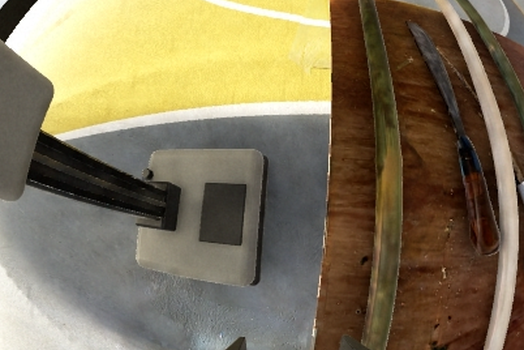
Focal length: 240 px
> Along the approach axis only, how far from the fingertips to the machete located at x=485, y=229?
8.6 centimetres.
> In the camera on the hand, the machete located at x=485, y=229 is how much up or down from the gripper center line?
Up 2.3 centimetres.
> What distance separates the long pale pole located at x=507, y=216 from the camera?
17.6 centimetres.
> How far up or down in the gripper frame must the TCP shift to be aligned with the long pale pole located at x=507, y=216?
Up 3.3 centimetres.
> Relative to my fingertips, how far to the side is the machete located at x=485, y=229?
Right 20.6 centimetres.
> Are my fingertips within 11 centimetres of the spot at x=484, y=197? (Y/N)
N.
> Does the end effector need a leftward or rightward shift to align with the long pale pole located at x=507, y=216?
Right.
